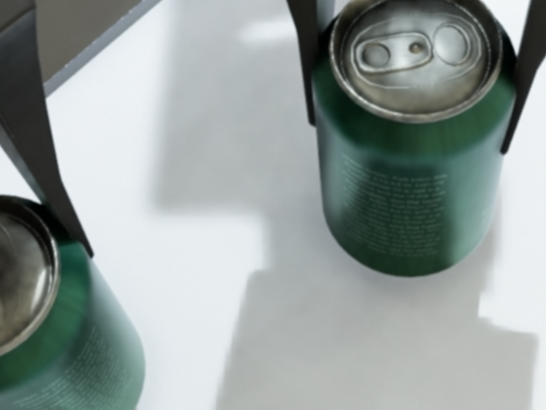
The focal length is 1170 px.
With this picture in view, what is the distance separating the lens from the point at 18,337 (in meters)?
0.342

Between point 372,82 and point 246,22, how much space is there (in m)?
0.187

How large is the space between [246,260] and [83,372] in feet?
0.416

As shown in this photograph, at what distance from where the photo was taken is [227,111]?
1.701 ft

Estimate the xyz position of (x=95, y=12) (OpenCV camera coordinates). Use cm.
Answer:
(-25.0, -27.1, 163.1)

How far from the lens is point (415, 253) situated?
1.403 feet

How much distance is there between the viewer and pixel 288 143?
0.509 metres

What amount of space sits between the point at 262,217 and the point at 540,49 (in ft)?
0.559

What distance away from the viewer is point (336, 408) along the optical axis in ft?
1.516

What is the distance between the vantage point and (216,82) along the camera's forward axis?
52.7 cm

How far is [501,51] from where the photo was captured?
362 mm

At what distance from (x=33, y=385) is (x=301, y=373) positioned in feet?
0.462

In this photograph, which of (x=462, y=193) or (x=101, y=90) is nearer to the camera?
(x=462, y=193)

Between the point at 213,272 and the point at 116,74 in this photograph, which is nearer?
the point at 213,272

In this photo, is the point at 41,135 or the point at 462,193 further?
the point at 462,193

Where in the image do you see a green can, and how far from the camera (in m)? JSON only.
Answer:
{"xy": [379, 100], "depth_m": 0.363}

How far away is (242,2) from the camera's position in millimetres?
550

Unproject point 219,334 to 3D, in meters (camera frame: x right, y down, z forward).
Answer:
(-0.022, 0.052, 0.477)
